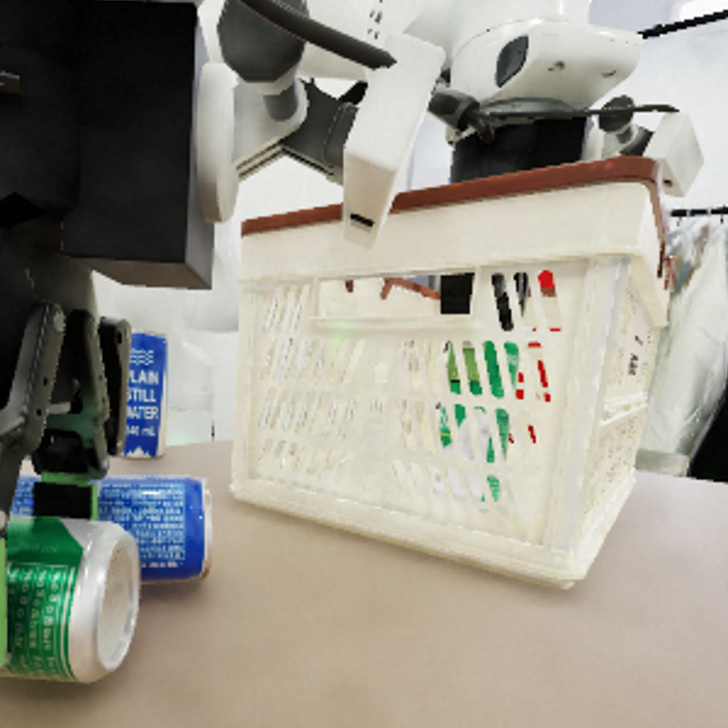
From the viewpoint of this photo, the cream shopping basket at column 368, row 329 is 14 in away.
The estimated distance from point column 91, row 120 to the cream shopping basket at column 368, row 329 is 9 in.
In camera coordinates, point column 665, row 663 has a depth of 8 in.
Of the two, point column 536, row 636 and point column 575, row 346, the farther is point column 575, row 346.
